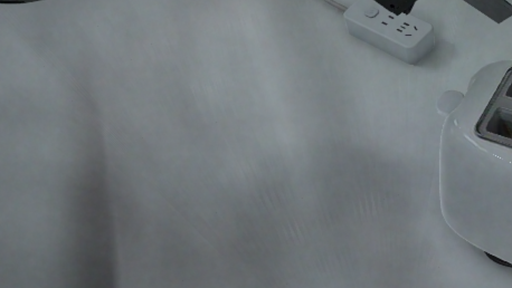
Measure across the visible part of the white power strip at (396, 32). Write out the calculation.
Actual size ≈ 12.1 cm
Edges: (348, 8), (431, 49)
Size in the image = √((431 - 348)² + (49 - 8)²) = 93 px
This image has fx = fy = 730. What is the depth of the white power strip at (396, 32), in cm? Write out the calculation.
Depth = focal length × actual size / size in the image = 730 × 12.1 / 93 = 95.0 cm
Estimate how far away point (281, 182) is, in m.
0.826
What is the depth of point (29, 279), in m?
0.805
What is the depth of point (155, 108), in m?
0.930
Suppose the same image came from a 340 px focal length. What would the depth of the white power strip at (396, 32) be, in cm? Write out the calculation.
Depth = focal length × actual size / size in the image = 340 × 12.1 / 93 = 44.2 cm
